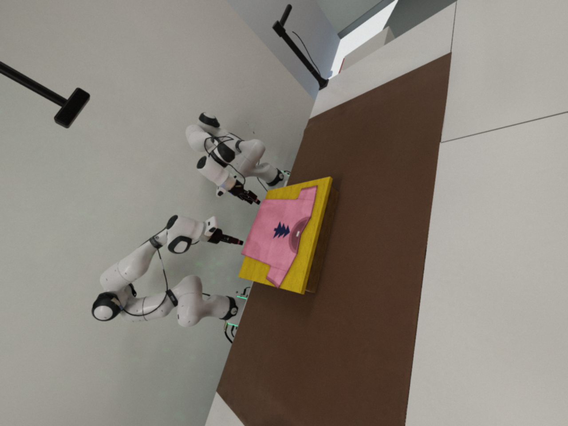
the board seen at (298, 280) depth value: 88.2 centimetres.
closest between point (285, 273) and point (420, 291): Point (420, 291).
depth at point (213, 124): 139.2 centimetres.
